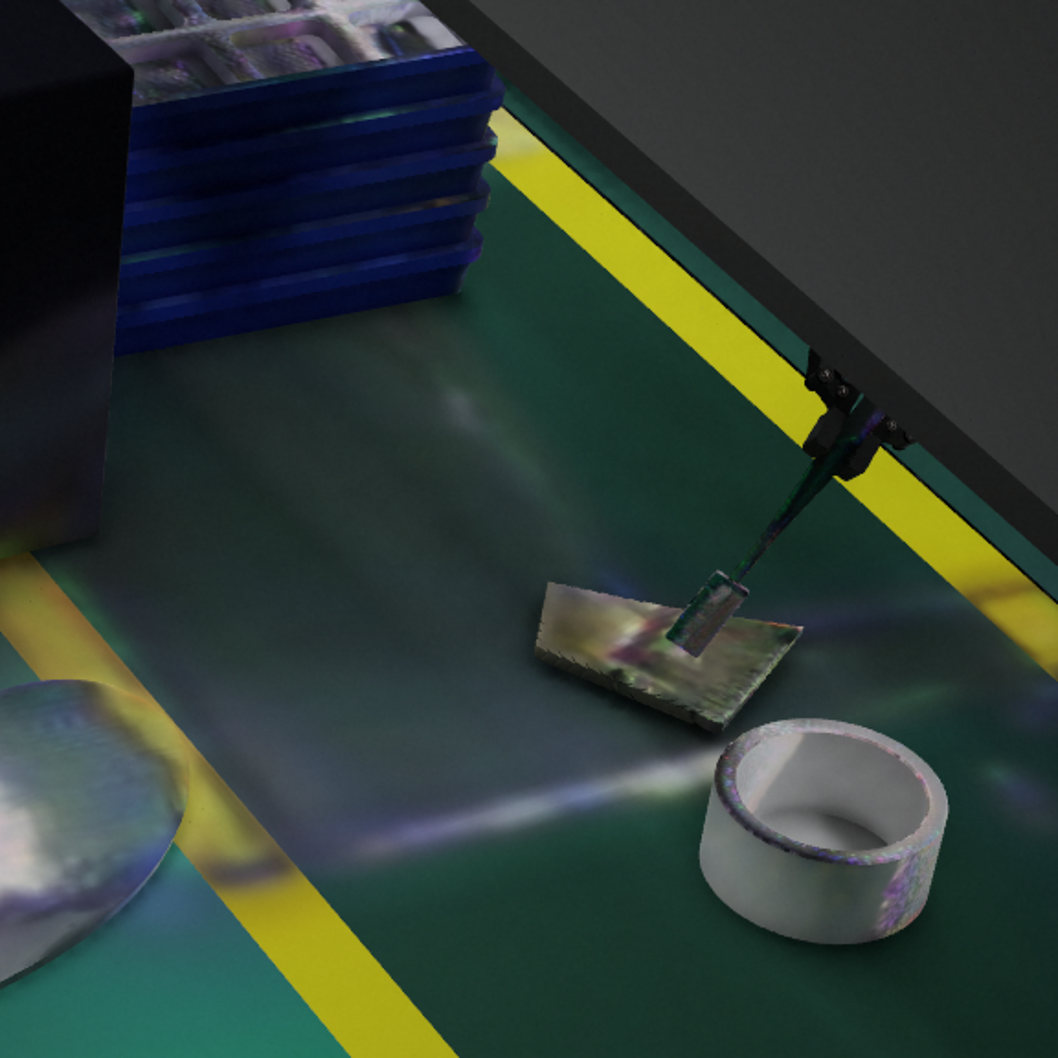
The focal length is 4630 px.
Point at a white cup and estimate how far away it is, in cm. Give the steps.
Location: (847, 847)
Edges: (709, 802), (936, 859)
Span in the image = √((936 − 709)² + (859 − 802)²) = 234 px
True span ≈ 9.7 cm
Depth = focal length × true span ÷ span in the image = 4630 × 9.7 ÷ 234 = 191.9 cm
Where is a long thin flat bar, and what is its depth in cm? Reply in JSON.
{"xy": [687, 630], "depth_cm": 204.0}
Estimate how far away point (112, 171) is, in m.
2.013
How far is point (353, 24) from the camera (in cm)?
228.3
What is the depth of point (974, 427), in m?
1.414
